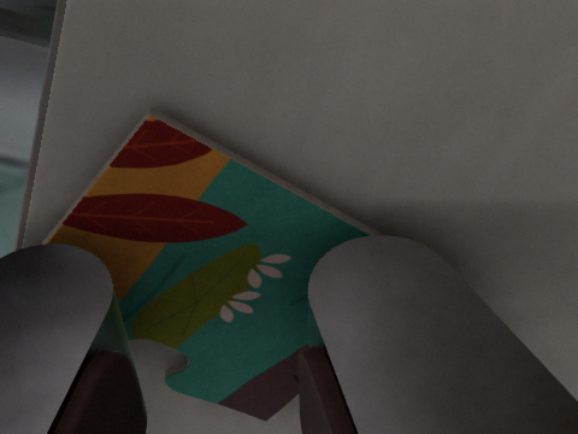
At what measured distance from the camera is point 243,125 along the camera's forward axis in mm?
116

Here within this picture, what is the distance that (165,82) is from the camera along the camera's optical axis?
111mm

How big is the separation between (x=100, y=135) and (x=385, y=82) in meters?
0.040

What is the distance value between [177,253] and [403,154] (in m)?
0.038

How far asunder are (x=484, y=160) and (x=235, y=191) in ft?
0.119

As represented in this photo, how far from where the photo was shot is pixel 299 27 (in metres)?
0.105

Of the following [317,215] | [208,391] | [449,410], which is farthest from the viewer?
[208,391]

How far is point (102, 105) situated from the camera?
113 millimetres

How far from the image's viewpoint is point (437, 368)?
106 mm

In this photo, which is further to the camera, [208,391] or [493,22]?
[208,391]

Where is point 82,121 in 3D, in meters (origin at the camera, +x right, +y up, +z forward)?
(-0.028, 0.013, 0.115)

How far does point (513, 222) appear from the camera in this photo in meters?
0.131

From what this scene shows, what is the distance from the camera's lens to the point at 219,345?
0.147 metres

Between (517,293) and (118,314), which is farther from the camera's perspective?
(517,293)

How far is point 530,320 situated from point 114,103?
8.2cm

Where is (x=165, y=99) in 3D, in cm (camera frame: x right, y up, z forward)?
(-1.7, 1.6, 11.3)

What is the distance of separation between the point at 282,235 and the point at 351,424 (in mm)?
36

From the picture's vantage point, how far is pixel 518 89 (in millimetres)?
113

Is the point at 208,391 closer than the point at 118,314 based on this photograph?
No

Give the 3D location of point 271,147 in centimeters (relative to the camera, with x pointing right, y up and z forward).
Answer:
(-0.2, 1.0, 11.9)

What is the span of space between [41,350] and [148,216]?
0.026 m

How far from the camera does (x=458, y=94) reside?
0.114 m

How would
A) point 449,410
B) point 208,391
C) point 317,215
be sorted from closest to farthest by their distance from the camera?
point 449,410
point 317,215
point 208,391
